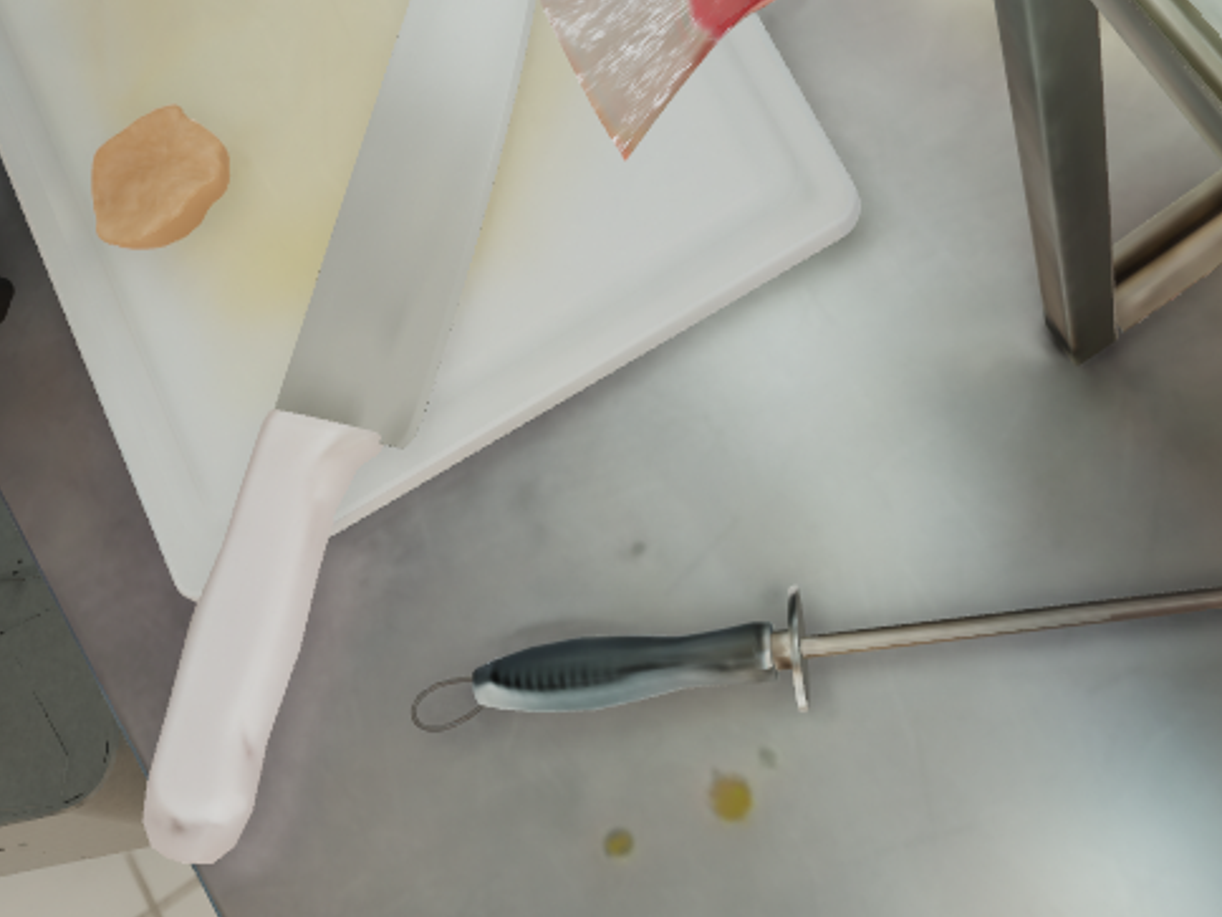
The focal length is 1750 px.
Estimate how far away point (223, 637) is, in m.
0.533
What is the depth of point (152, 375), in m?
0.575
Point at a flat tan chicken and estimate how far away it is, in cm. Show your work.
Position in the image: (160, 167)
Edges: (95, 226), (216, 136)
Span in pixels = √((216 − 95)² + (226 − 136)²) = 151 px
True span ≈ 4.9 cm
Distance = focal length × true span / span in pixels = 1750 × 4.9 / 151 = 56.8 cm
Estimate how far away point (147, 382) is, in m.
0.576
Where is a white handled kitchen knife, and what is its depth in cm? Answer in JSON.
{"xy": [369, 332], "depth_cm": 55.0}
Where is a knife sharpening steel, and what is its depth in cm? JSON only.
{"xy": [695, 660], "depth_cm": 50.4}
